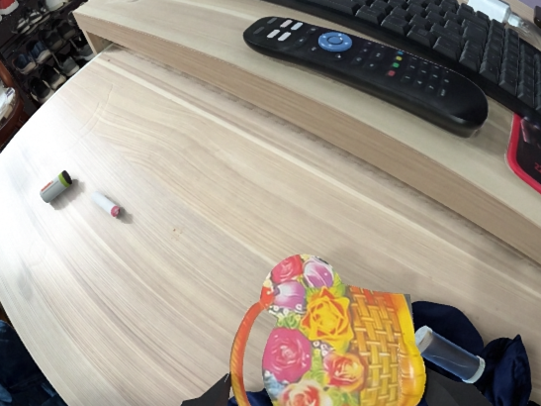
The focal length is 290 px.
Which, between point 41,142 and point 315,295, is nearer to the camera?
point 315,295

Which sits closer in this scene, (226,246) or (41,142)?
(226,246)

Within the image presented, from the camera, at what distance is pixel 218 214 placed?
0.785 feet

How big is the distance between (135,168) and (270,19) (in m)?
0.186

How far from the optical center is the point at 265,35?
0.629 ft

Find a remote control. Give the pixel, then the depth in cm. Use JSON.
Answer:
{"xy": [382, 77], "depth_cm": 15.7}

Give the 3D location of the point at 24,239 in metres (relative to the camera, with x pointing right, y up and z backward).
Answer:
(-0.270, -0.047, -0.236)

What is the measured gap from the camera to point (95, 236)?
23.5 centimetres

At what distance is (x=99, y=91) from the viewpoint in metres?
0.320

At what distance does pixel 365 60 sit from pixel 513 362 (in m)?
0.255

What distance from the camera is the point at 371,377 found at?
115 millimetres

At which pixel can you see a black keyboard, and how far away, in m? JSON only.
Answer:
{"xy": [352, 2], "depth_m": 0.199}

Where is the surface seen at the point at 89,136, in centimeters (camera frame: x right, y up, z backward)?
(-21.3, 7.2, -28.7)

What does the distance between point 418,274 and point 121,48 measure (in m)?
0.484

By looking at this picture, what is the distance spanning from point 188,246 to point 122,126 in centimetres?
16.7

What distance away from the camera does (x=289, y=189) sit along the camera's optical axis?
0.804 feet

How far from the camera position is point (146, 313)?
206 millimetres

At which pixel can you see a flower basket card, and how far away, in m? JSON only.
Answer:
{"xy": [372, 365], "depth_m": 0.118}

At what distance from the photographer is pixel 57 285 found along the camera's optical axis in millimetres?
216

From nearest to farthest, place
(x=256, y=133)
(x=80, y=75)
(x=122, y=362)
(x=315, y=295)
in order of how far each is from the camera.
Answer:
(x=315, y=295)
(x=122, y=362)
(x=256, y=133)
(x=80, y=75)

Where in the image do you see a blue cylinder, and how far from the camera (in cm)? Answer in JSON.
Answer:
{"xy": [433, 353], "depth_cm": 14.6}
